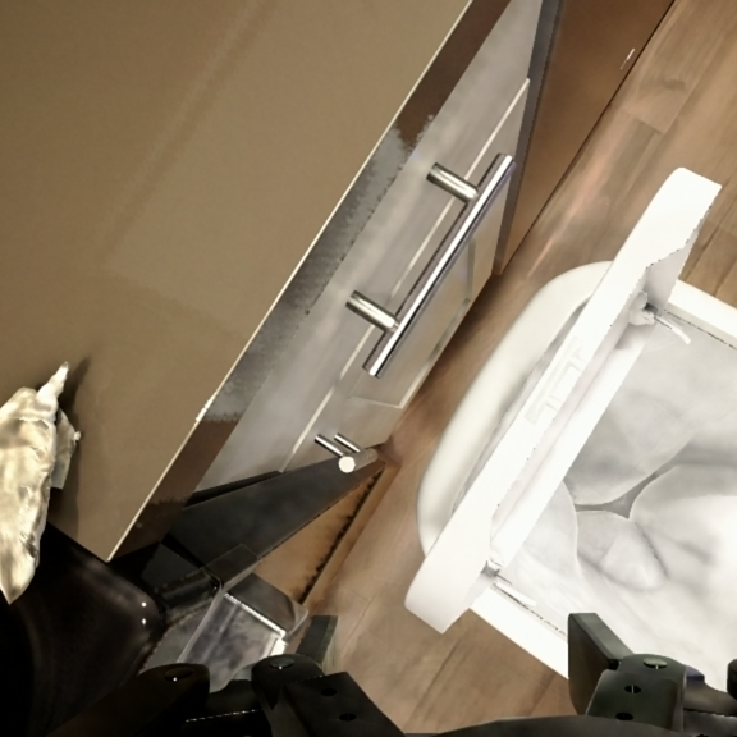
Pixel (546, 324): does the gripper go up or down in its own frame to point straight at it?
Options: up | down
up
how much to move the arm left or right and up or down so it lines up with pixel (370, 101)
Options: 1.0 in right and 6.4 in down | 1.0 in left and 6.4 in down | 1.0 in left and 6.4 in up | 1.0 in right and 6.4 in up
1.0 in left and 6.4 in up
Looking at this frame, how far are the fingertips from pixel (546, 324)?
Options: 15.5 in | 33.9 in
15.5 in
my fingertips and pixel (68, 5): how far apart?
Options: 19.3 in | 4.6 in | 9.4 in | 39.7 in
9.4 in
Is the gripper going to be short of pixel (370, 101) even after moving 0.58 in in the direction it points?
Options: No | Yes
Yes
